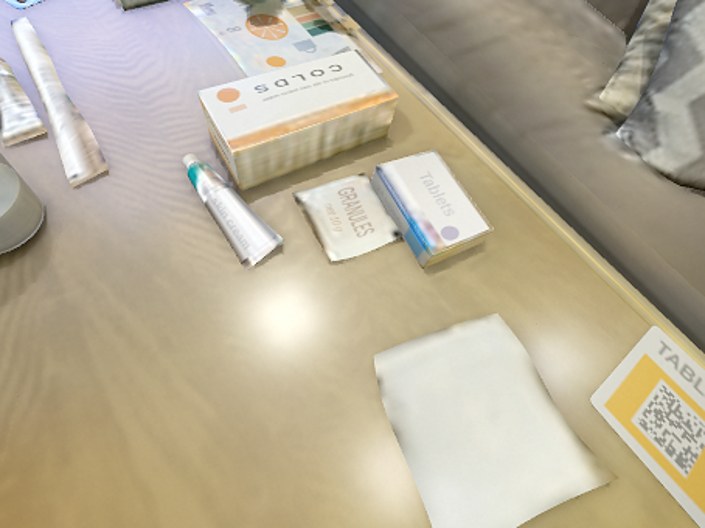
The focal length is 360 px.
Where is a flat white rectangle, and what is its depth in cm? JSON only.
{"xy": [485, 451], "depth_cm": 24.2}
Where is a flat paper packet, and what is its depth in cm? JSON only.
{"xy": [365, 227], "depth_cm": 31.4}
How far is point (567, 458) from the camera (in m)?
0.245
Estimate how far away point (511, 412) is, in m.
0.256
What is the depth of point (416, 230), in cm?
29.6
